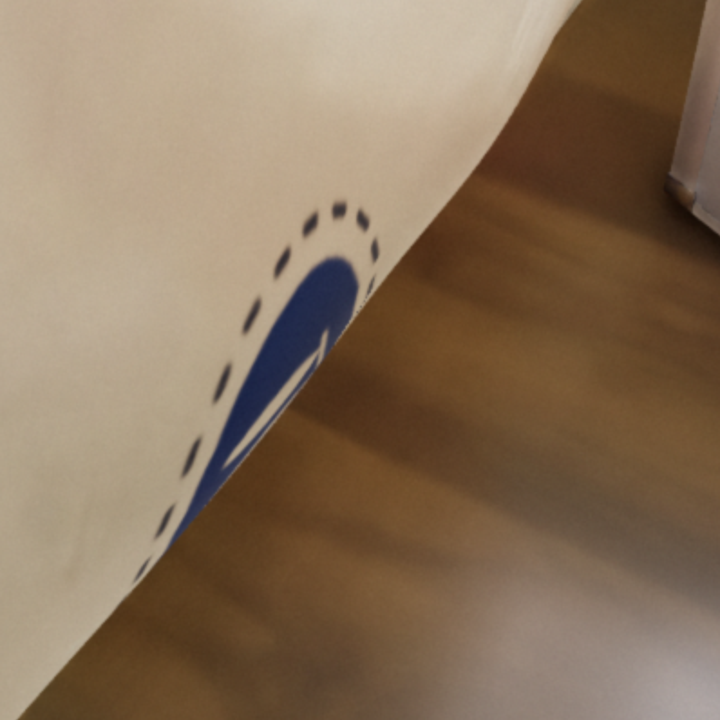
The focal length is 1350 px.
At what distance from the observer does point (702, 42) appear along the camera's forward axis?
0.494m

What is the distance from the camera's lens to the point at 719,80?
0.497 m

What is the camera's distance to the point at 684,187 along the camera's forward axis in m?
0.544

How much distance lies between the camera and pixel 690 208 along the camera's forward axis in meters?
0.548

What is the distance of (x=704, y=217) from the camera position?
0.544 meters
